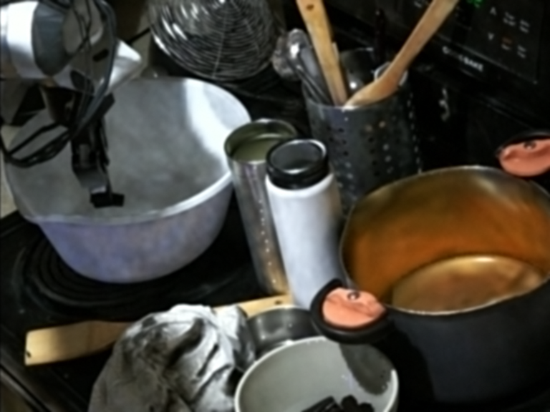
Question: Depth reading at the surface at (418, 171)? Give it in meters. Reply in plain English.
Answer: Along the camera's viewing axis, the surface at (418, 171) is 1.94m out.

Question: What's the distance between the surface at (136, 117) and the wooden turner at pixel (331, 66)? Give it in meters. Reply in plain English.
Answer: The 3D distance between the surface at (136, 117) and the wooden turner at pixel (331, 66) comes to 0.28m.

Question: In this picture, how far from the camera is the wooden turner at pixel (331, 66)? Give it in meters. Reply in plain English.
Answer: Along the camera's viewing axis, the wooden turner at pixel (331, 66) is 1.89m out.

